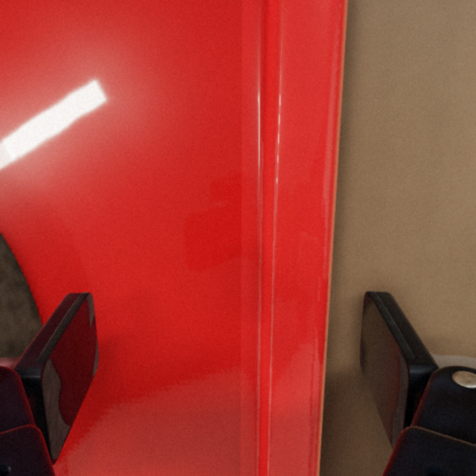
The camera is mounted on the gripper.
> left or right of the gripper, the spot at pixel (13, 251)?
Left.
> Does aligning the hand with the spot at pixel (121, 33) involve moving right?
No.
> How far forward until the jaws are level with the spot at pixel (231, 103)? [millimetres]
17 mm.
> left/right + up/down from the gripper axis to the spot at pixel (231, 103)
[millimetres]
Right 1 mm, then up 55 mm.
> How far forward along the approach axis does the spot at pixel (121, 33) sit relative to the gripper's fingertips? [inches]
1.1 in.
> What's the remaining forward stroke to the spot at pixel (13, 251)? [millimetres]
42 mm.
